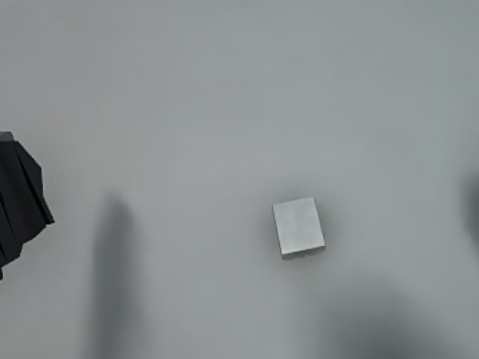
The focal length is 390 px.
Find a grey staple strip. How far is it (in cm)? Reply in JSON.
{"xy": [305, 233], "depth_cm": 10.3}
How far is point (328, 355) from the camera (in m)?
0.097
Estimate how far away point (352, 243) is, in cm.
10.8
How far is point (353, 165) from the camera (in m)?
0.117
